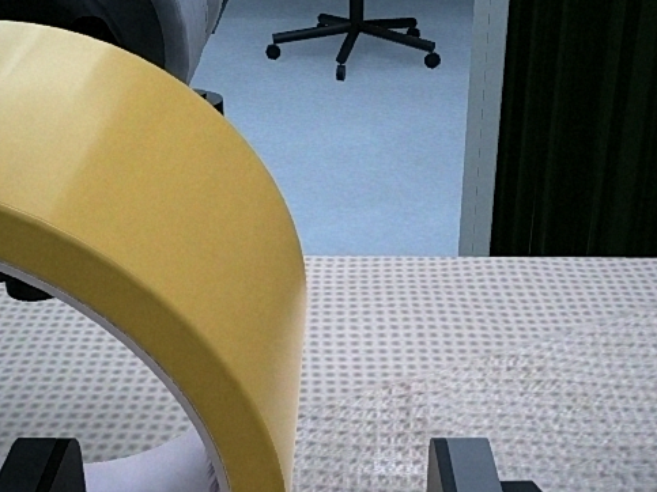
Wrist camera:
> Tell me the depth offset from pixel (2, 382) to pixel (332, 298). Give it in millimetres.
Approximately 90 millimetres.
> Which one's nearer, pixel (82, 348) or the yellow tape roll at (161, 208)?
The yellow tape roll at (161, 208).
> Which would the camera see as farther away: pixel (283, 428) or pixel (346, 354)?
Pixel (346, 354) is the farther one.
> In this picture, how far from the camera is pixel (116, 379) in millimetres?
That's 590 millimetres.
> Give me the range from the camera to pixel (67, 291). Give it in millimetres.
Estimated at 103 millimetres.
